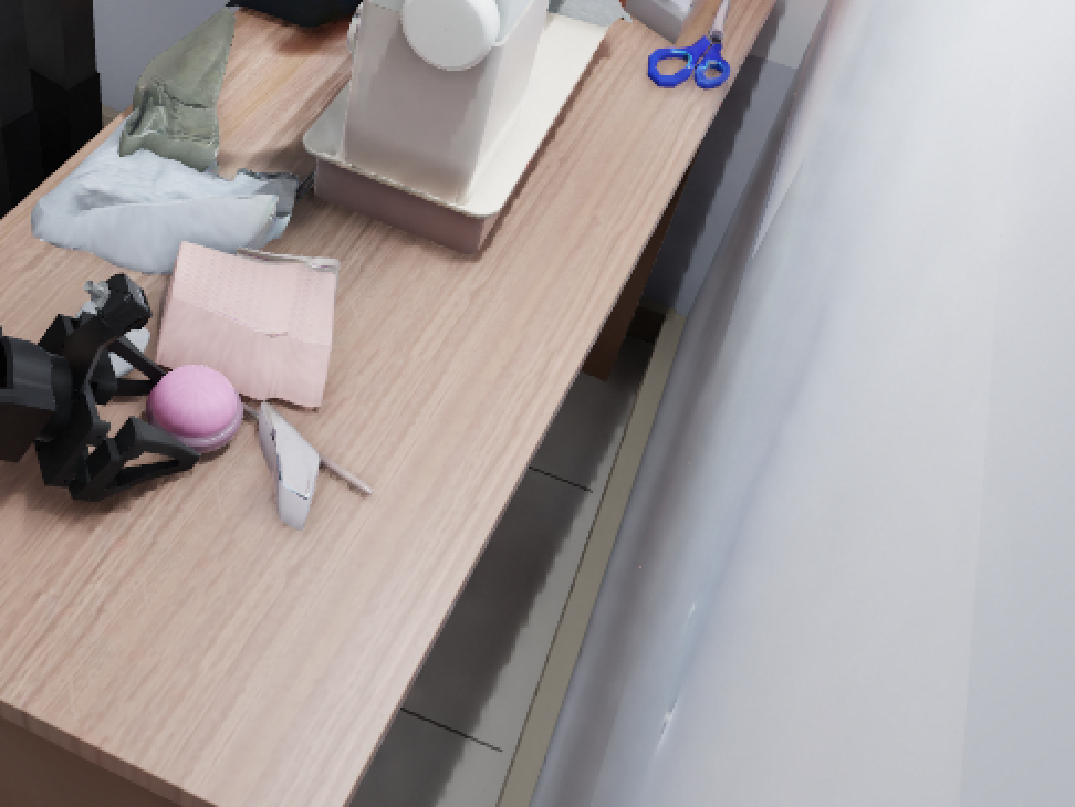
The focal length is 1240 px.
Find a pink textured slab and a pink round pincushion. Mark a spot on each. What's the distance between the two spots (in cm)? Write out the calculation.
Pink textured slab: pixel (211, 312), depth ≈ 91.8 cm
Pink round pincushion: pixel (213, 401), depth ≈ 85.4 cm
Difference across the image ≈ 6.6 cm
Depth difference = 91.8 - 85.4 = 6.4 cm
Total distance = √(difference across the image² + depth difference²) = √(6.6² + 6.4²) = 9.2 cm
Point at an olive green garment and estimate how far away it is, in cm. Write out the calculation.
Position in the image: (184, 78)
Edges: (140, 75), (218, 90)
Size in pixels = √((218 - 140)² + (90 - 75)²) = 79 px
True size ≈ 7.4 cm
Depth = focal length · true size / size in pixels = 1240 · 7.4 / 79 = 116.2 cm
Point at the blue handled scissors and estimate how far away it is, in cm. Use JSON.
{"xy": [697, 51], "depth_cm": 127.7}
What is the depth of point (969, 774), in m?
0.277
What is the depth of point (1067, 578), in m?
0.265
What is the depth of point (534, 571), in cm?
174.2
